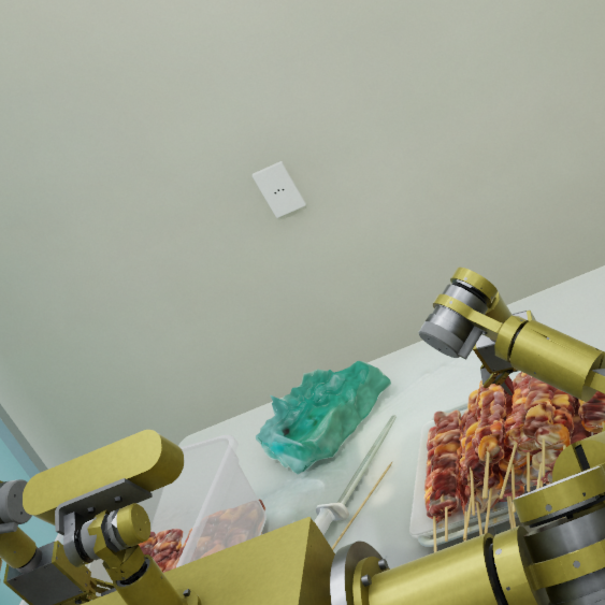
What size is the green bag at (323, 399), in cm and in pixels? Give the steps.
Physical span ≈ 24.3 cm
Endpoints: (273, 459), (356, 361)
Apparent span = √((356 - 273)² + (459 - 361)²) = 128 px
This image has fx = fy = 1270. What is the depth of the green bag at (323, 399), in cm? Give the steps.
Distance from the camera = focal length × physical span / apparent span = 1270 × 24.3 / 128 = 241.1 cm
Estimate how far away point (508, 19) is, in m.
2.637
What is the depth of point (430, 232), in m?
2.832
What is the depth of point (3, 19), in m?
2.632
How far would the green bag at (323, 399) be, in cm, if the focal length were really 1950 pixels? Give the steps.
Distance from the camera = focal length × physical span / apparent span = 1950 × 24.3 / 128 = 370.2 cm
